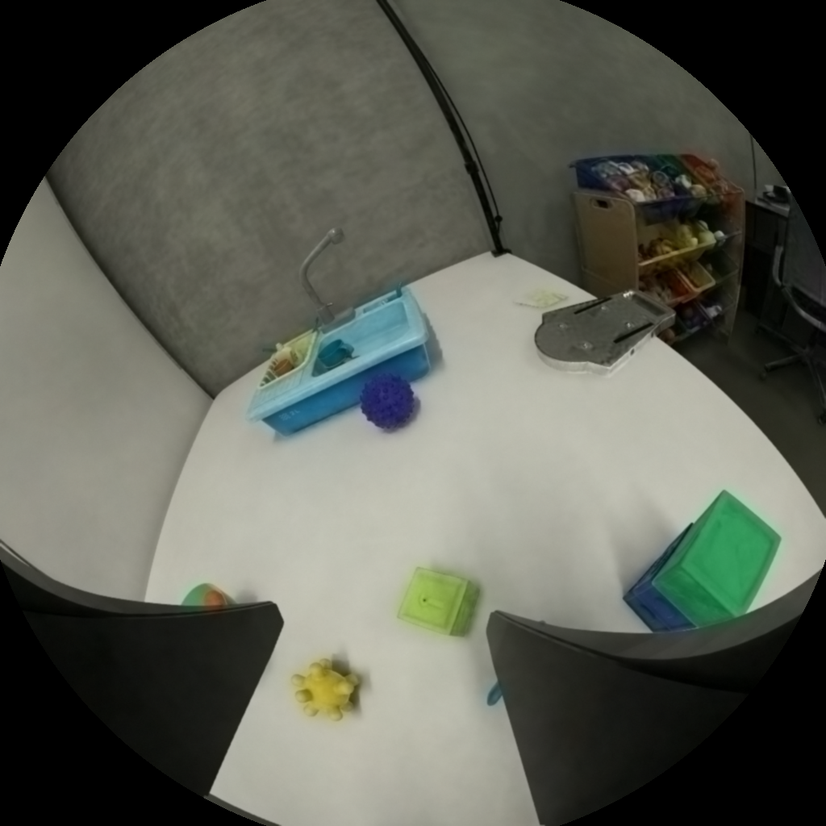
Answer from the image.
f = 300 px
The yellow spiky toy at [327, 698]: nearer than 10 cm to the end effector's fingertips?
no
Would a 60 cm advance of the TCP along its approach vector fall short of the purple blue ball at [386, 393]?
no
In the direction the gripper is pointing, how far off is the spot at [368, 512]? No need to be exact. Reply in plain English.
Roughly 29 cm ahead of the tips.
